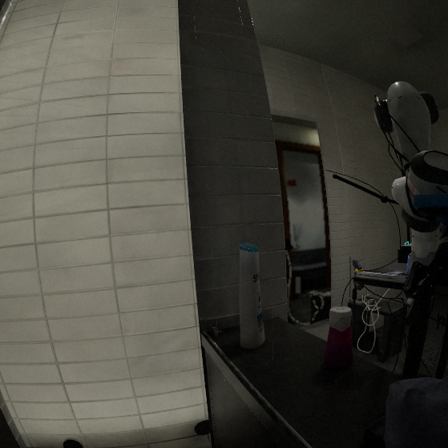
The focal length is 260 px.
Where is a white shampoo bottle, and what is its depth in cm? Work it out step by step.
Location: (256, 324)
Edges: (249, 243), (253, 348)
Apparent size = √((253 − 249)² + (348 − 243)²) = 105 px
Real size ≈ 21.4 cm
Distance from the camera = focal length × real size / apparent size = 260 × 21.4 / 105 = 53.0 cm
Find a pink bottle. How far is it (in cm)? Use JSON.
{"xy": [342, 344], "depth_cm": 37.4}
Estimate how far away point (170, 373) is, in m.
0.763
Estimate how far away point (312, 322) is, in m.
2.060
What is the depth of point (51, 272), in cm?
65.2
